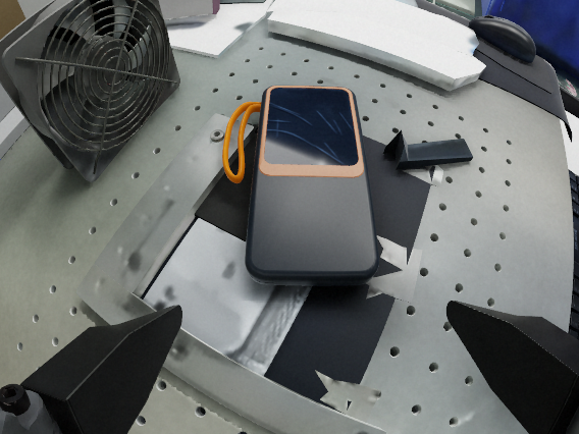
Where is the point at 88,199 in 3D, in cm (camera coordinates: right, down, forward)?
(-14.6, -1.2, 19.4)

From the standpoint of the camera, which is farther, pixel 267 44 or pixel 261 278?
pixel 267 44

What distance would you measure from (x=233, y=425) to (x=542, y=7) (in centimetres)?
65.6

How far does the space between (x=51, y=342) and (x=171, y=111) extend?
19.5 centimetres

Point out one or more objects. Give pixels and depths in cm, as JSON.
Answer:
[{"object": "black clip", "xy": [407, 151], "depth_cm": 19.9}, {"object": "black mouse", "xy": [512, 45], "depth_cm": 28.0}, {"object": "fan", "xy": [70, 46], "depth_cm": 15.3}]

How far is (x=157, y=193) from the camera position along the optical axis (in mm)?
183

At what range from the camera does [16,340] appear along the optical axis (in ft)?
0.468

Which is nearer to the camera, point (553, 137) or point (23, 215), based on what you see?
point (23, 215)

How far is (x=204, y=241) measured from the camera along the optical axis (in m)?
0.175

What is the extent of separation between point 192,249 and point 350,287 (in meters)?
0.092

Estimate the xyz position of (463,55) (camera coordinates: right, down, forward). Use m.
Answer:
(0.186, -0.172, 0.267)

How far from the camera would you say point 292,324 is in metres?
0.154

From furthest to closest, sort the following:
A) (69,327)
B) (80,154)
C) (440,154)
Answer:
(440,154) > (80,154) > (69,327)

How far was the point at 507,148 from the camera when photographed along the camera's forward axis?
0.714ft

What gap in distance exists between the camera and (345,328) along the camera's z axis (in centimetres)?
15.5

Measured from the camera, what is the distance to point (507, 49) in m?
0.288

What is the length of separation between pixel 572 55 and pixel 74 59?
692 millimetres

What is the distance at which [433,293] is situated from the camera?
0.163 metres
